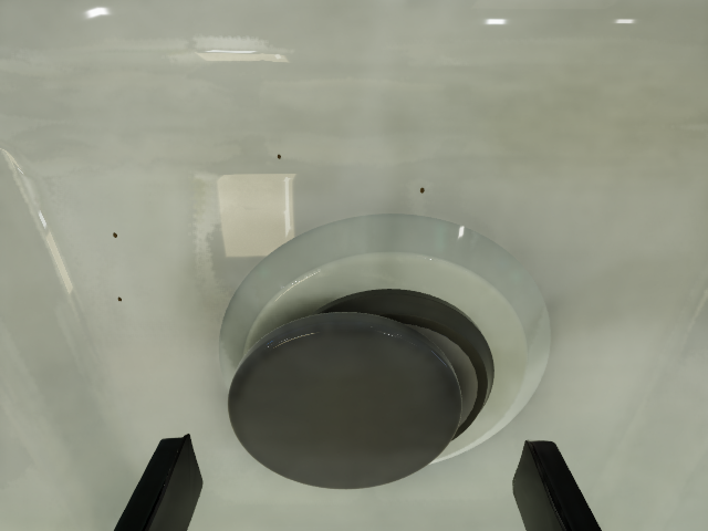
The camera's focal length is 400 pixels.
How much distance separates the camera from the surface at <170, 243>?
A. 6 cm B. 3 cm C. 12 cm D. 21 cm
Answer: C
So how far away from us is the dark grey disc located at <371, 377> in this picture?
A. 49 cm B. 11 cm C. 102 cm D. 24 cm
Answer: B
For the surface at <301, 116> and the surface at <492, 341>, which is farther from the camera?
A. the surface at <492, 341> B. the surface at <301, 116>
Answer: A
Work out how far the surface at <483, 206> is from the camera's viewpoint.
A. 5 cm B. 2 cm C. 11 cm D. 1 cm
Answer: C
